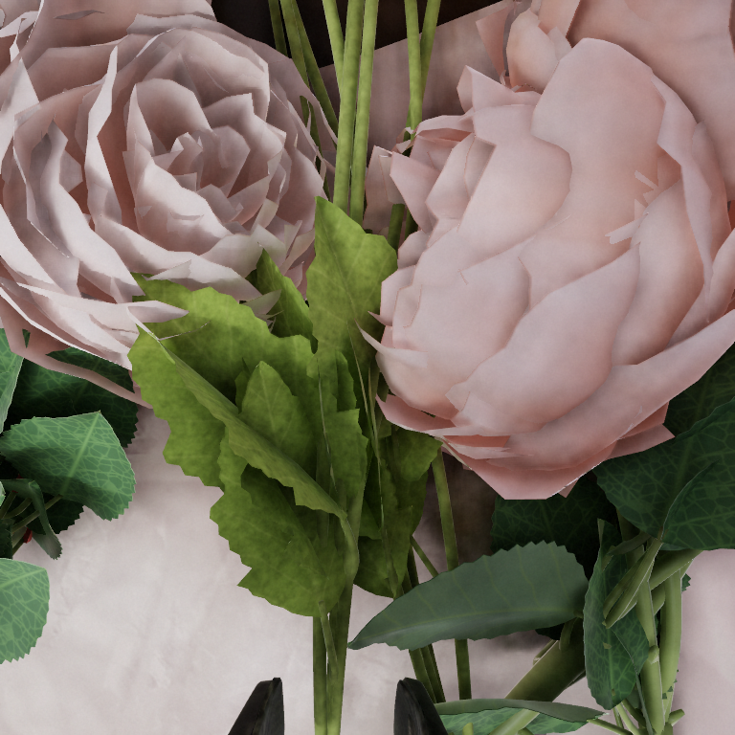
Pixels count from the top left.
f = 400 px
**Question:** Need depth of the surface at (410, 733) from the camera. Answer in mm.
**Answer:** approximately 73 millimetres

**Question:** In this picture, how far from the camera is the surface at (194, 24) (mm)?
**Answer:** approximately 80 millimetres

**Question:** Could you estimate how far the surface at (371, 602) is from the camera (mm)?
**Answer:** approximately 114 millimetres

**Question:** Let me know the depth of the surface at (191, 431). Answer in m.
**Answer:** approximately 0.076 metres

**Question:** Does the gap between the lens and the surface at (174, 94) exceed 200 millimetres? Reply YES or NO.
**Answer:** NO

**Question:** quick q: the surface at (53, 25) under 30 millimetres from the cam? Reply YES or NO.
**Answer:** NO

